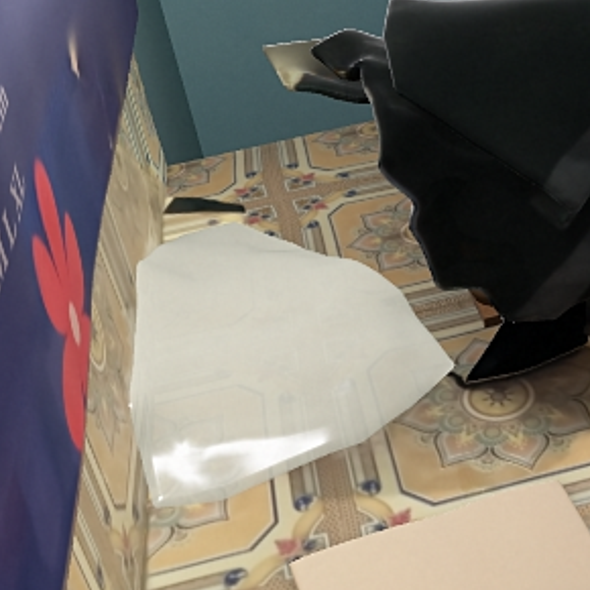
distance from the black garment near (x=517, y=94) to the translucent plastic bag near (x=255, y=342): 44.1cm
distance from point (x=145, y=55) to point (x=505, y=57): 123.4cm
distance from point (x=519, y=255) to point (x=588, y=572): 28.0cm
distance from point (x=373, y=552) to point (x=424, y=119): 39.3cm
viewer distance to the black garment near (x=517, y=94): 82.1cm
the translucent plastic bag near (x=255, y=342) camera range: 111.0cm
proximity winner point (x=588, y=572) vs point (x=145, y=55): Point (x=588, y=572)
